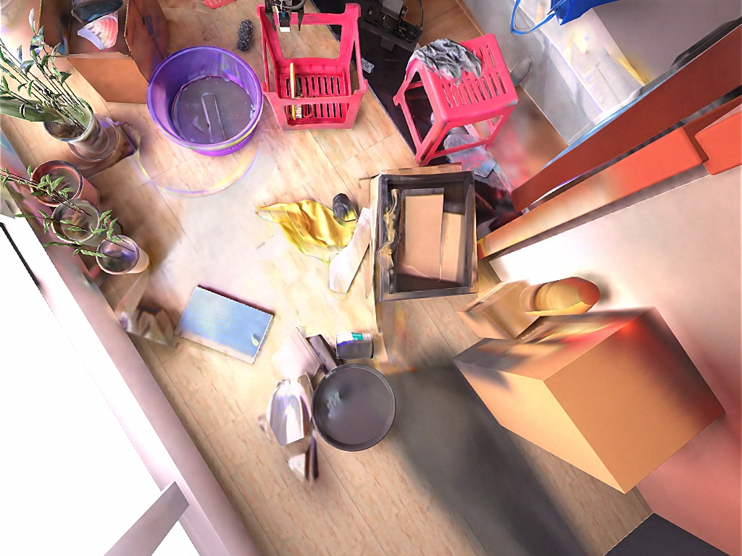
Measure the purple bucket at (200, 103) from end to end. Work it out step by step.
Physical size: about 38.7 cm
Opposite edges: (152, 76), (258, 120)
Apparent size = sqrt((258 - 152)^2 + (120 - 76)^2) = 115 px
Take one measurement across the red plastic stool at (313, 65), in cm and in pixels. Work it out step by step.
Physical size: about 32.6 cm
Opposite edges: (264, 69), (361, 62)
Apparent size = sqrt((361 - 264)^2 + (69 - 62)^2) = 97 px
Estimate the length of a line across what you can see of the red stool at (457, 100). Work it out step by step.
Physical size: about 39.5 cm
Opposite edges: (405, 119), (512, 82)
Apparent size = sqrt((512 - 405)^2 + (119 - 82)^2) = 113 px
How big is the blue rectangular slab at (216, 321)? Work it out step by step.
Physical size: about 29.3 cm
Opposite edges: (184, 309), (262, 339)
Apparent size = sqrt((262 - 184)^2 + (339 - 309)^2) = 84 px
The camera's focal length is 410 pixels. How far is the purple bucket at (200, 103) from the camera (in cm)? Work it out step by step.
Depth = focal length * physical size / apparent size = 410 * 38.7 / 115 = 138.0 cm
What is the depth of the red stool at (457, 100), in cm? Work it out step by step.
Depth = focal length * physical size / apparent size = 410 * 39.5 / 113 = 143.3 cm
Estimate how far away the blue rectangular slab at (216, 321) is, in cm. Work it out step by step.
Depth = focal length * physical size / apparent size = 410 * 29.3 / 84 = 143.0 cm
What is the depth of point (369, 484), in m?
1.45
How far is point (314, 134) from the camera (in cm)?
158.2
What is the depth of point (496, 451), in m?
1.52
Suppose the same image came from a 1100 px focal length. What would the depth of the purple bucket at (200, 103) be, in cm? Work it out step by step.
Depth = focal length * physical size / apparent size = 1100 * 38.7 / 115 = 370.2 cm
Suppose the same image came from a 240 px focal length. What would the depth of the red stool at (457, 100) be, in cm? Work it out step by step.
Depth = focal length * physical size / apparent size = 240 * 39.5 / 113 = 83.9 cm
